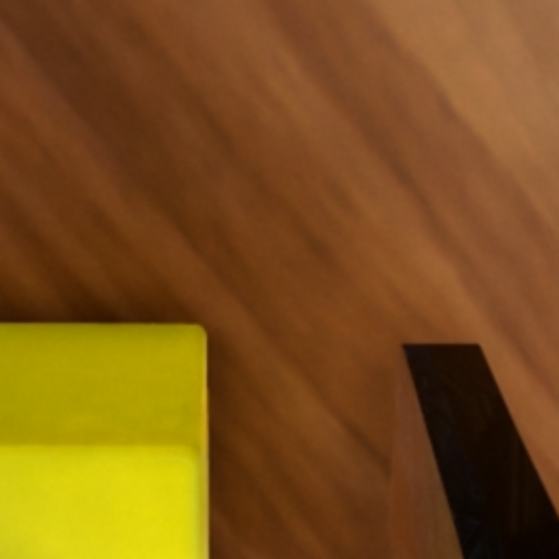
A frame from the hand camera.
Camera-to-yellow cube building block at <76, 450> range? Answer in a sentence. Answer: I'd say 10 cm.
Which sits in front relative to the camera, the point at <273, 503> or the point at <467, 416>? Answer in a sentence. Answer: The point at <467, 416> sits closer.
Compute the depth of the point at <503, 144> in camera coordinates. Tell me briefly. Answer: Close to 12 cm.
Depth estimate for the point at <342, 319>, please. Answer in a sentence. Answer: That's 13 cm.
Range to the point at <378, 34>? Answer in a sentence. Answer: I'd say 12 cm.
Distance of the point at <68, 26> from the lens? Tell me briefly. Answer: About 11 cm from the camera.
